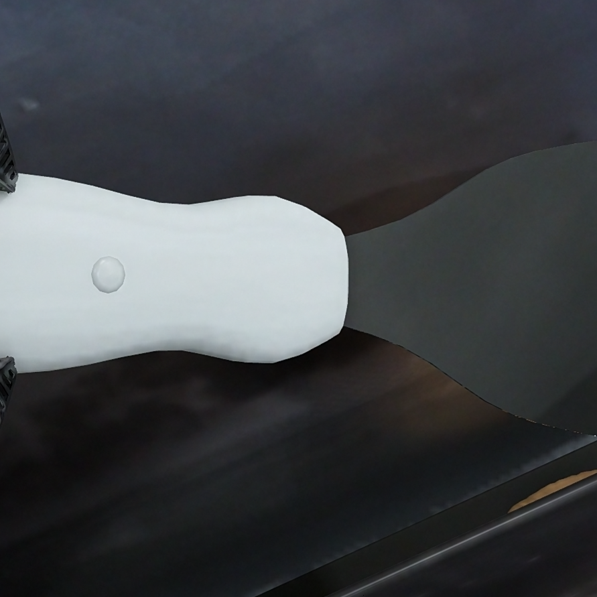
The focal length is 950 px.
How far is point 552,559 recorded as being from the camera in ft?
0.89

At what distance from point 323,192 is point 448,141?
5.2 centimetres

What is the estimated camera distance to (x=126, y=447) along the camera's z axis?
0.42 metres

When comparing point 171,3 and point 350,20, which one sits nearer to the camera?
point 171,3

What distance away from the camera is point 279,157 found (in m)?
0.34

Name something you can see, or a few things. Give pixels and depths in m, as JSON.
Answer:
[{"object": "scraper", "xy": [64, 254], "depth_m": 0.195}]

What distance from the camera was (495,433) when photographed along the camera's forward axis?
0.50 metres

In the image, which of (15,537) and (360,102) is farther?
(15,537)

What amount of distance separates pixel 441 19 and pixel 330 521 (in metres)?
0.28

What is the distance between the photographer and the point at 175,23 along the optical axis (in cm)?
29.6

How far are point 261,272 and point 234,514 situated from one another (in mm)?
273

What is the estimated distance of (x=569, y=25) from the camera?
34.3cm

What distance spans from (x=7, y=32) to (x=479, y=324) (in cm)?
16.7

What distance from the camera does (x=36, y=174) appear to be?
316 millimetres

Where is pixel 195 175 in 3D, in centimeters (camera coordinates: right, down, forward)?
(-3.6, -4.4, 33.6)

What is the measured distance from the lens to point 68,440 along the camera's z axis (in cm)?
40.4

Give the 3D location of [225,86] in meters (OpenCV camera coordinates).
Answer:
(-0.024, -0.071, 0.316)

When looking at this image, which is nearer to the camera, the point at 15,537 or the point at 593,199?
the point at 593,199
